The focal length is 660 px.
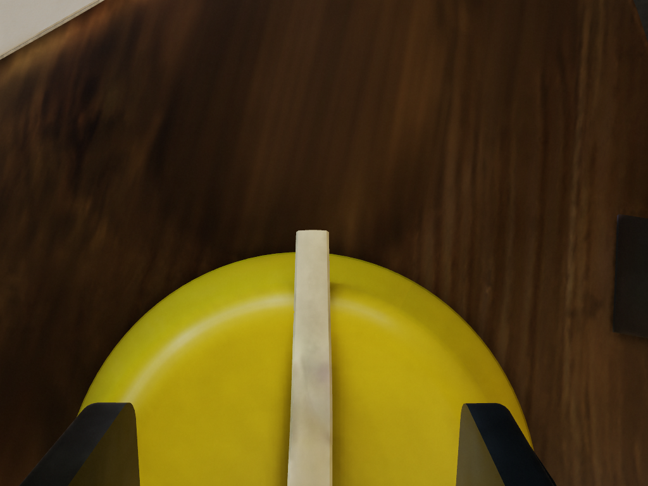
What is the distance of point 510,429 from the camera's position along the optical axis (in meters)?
0.09

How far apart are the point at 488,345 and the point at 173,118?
162 mm

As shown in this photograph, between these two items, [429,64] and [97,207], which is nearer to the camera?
[97,207]

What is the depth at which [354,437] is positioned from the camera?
183 millimetres

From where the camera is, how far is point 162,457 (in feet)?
0.59

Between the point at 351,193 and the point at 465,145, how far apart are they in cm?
5.4

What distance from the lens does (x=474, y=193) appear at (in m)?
0.28

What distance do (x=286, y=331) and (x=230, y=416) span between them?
2.9 cm

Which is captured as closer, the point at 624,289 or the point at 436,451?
the point at 436,451

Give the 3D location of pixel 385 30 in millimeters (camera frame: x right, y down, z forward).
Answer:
(28, -96, 297)

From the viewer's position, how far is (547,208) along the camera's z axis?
27.3cm

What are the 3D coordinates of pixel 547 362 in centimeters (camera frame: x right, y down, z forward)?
(8.6, 4.6, 25.5)

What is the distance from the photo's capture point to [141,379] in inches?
7.44

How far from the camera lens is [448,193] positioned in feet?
0.90

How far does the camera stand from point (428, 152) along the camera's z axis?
28.0 centimetres

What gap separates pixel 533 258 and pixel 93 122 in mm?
193

